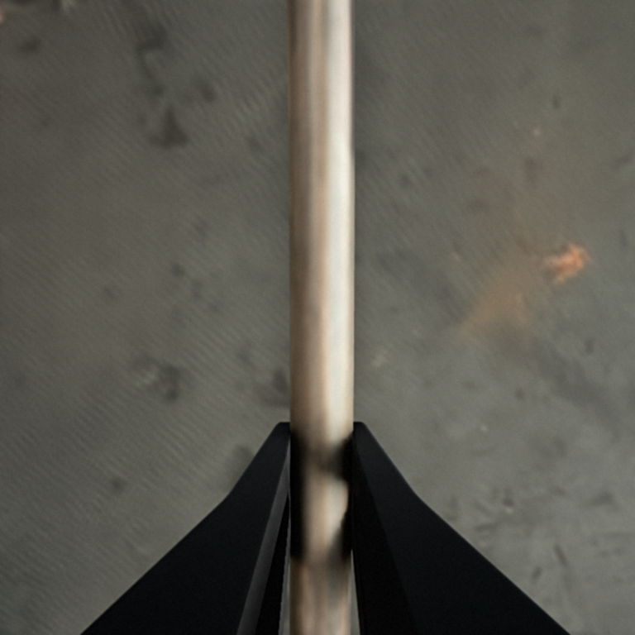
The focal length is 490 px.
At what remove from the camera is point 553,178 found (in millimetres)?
160

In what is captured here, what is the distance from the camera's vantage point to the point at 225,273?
163mm

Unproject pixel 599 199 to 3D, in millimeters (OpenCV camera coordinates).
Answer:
(92, -39, 160)

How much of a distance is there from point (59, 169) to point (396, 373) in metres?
0.13

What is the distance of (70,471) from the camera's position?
6.59 inches

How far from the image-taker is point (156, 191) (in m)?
0.16

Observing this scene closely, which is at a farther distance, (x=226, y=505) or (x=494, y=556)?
(x=494, y=556)

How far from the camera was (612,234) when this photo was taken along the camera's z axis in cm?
16.1

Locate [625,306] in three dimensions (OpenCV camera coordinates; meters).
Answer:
(0.102, -0.004, 0.162)

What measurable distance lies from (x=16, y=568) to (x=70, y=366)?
0.07 meters

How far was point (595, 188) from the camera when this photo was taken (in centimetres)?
16.0

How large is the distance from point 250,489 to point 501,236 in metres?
0.12

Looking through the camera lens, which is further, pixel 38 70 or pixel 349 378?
pixel 38 70

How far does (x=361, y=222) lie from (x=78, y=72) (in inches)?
4.09

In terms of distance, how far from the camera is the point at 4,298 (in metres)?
0.16

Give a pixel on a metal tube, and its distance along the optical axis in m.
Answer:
(331, 591), 0.099 m

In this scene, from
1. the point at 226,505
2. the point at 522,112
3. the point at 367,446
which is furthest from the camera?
the point at 522,112

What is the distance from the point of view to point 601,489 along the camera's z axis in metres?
0.17
